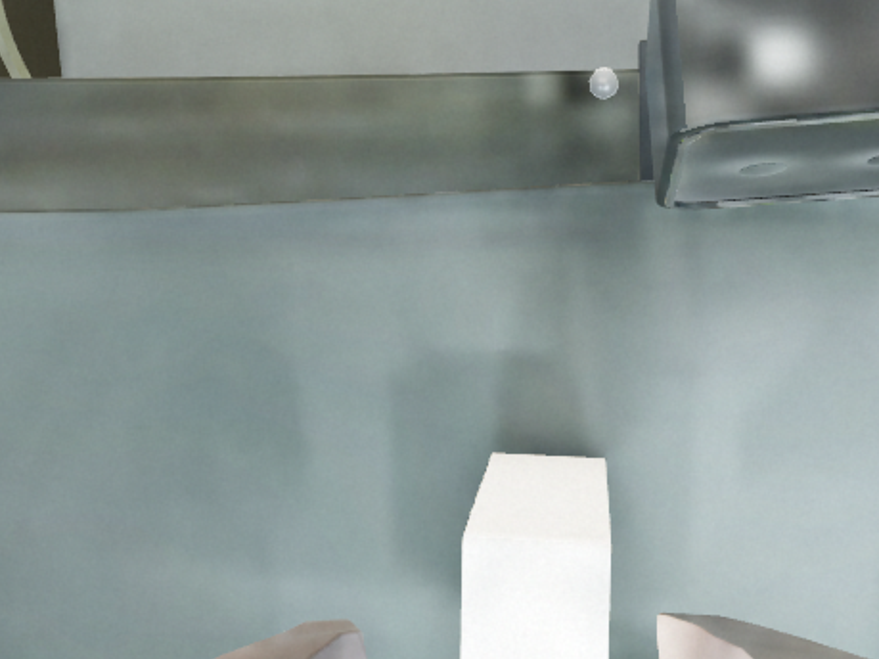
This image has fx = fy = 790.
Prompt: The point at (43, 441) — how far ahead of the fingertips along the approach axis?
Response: 1.8 in

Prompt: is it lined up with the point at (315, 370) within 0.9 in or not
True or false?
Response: false

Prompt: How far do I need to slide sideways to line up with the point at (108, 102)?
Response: left: 3.1 in

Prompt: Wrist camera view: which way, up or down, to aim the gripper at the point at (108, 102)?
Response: up

